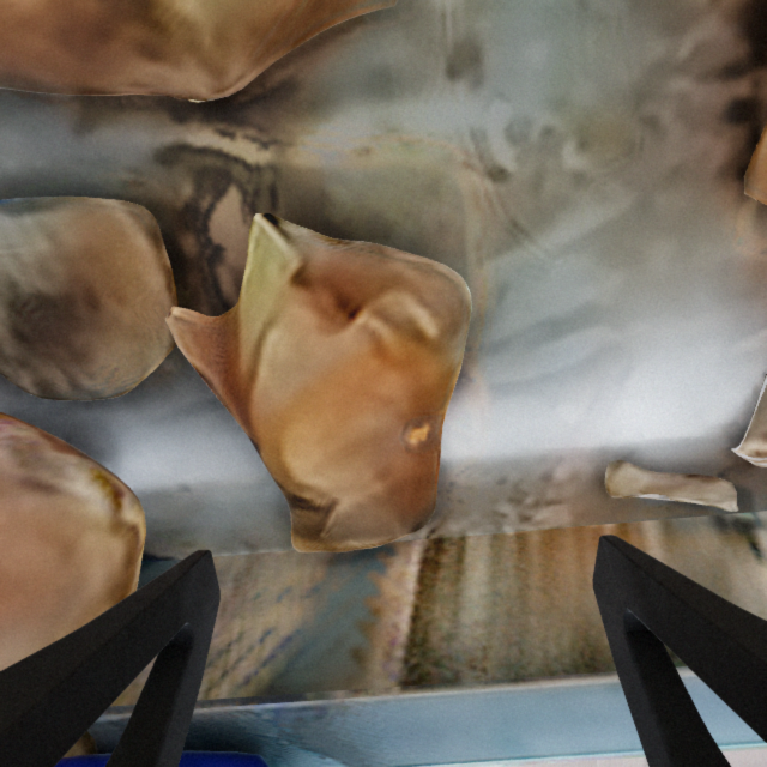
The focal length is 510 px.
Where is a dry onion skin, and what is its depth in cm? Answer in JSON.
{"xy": [642, 481], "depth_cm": 18.6}
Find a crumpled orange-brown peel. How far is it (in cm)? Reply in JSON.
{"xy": [327, 430], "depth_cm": 16.1}
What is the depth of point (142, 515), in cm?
16.1
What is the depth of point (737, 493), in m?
0.195
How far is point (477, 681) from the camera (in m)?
0.150
